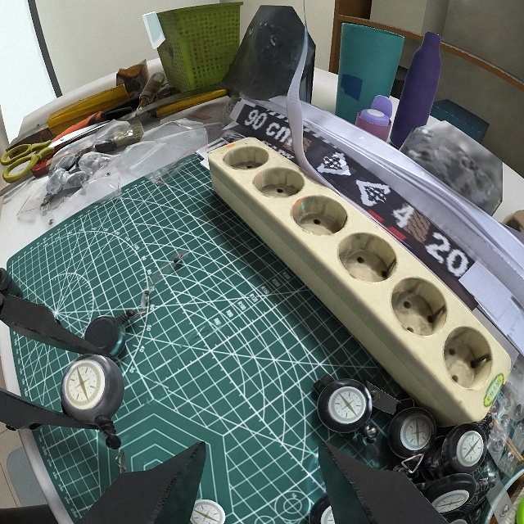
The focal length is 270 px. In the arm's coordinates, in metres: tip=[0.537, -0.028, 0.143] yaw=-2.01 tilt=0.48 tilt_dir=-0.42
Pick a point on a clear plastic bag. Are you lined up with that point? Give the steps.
Clear plastic bag: pixel (156, 155)
Going straight down, the gripper lands at: (263, 442)
Error right in the picture ≈ -0.122 m
Error up in the picture ≈ 0.269 m
Picture right, in the arm's axes = (cos(yaw), sin(yaw)) = (cos(-2.01), sin(-2.01)) = (-0.425, -0.905)
Picture up, in the arm's axes = (-sin(yaw), cos(yaw)) = (0.905, -0.425)
Move = error right · picture right + error up · picture up = -0.122 · (-0.425, -0.905) + 0.269 · (0.905, -0.425) = (0.295, -0.004) m
Goal = tip + move = (0.537, -0.028) + (0.295, -0.004) = (0.832, -0.032) m
Length of the move = √(0.295² + (-0.004)²) = 0.295 m
Lined up (within 0.02 m)? 0.295 ≥ 0.02, so no
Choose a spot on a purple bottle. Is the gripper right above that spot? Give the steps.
Purple bottle: pixel (406, 118)
Going straight down, the gripper lands at: (263, 442)
Error right in the picture ≈ 0.182 m
Error up in the picture ≈ 0.316 m
Picture right, in the arm's axes = (cos(yaw), sin(yaw)) = (cos(-2.01), sin(-2.01)) = (-0.425, -0.905)
Picture up, in the arm's axes = (-sin(yaw), cos(yaw)) = (0.905, -0.425)
Move = error right · picture right + error up · picture up = 0.182 · (-0.425, -0.905) + 0.316 · (0.905, -0.425) = (0.209, -0.299) m
Goal = tip + move = (0.537, -0.028) + (0.209, -0.299) = (0.746, -0.327) m
Length of the move = √(0.209² + (-0.299)²) = 0.365 m
Lined up (within 0.02 m)? 0.365 ≥ 0.02, so no
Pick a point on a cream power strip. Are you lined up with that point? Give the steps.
Cream power strip: pixel (307, 210)
Going straight down, the gripper lands at: (263, 442)
Error right in the picture ≈ 0.034 m
Error up in the picture ≈ 0.158 m
Picture right, in the arm's axes = (cos(yaw), sin(yaw)) = (cos(-2.01), sin(-2.01)) = (-0.425, -0.905)
Picture up, in the arm's axes = (-sin(yaw), cos(yaw)) = (0.905, -0.425)
Move = error right · picture right + error up · picture up = 0.034 · (-0.425, -0.905) + 0.158 · (0.905, -0.425) = (0.129, -0.098) m
Goal = tip + move = (0.537, -0.028) + (0.129, -0.098) = (0.666, -0.126) m
Length of the move = √(0.129² + (-0.098)²) = 0.162 m
Lined up (within 0.02 m)? 0.162 ≥ 0.02, so no
